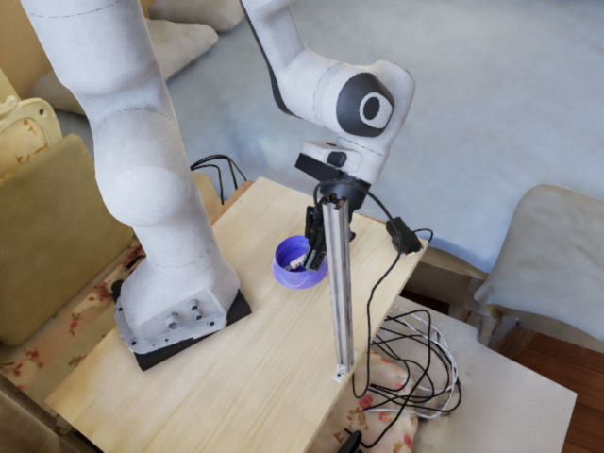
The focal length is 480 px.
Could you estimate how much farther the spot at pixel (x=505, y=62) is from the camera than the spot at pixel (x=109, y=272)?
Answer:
Approx. 50.4 cm
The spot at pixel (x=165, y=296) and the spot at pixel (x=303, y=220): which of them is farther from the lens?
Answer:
The spot at pixel (x=303, y=220)
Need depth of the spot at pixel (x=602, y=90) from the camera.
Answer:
Approx. 164.1 cm
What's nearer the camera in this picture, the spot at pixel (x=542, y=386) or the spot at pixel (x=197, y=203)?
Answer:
The spot at pixel (x=197, y=203)
